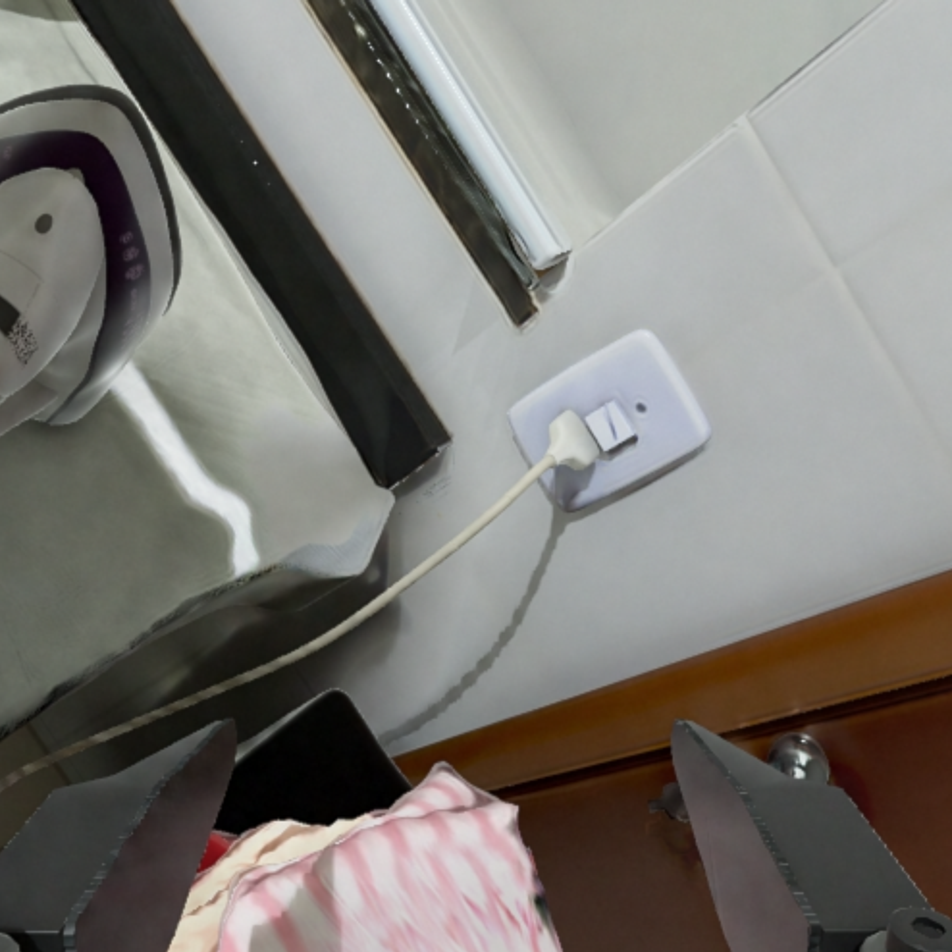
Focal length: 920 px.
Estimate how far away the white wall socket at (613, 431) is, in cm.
55.3
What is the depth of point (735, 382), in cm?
50.8
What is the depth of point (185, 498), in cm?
57.3
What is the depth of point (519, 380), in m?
0.588
